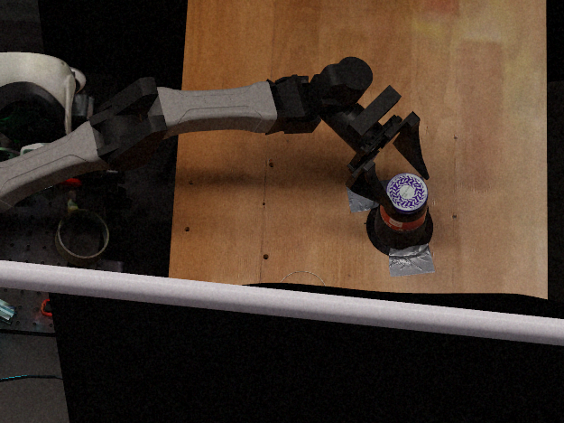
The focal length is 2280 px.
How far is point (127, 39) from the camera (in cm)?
440.7
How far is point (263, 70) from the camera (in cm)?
371.6
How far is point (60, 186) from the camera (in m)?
3.618
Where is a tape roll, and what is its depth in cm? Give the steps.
Pixel: (79, 260)
Edges: (73, 263), (91, 210)
Apparent size = √((91 - 73)² + (263 - 210)²) = 56 px
True size ≈ 8.9 cm
Depth = focal length · true size / apparent size = 2280 · 8.9 / 56 = 362.4 cm
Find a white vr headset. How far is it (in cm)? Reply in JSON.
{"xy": [42, 83], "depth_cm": 347.0}
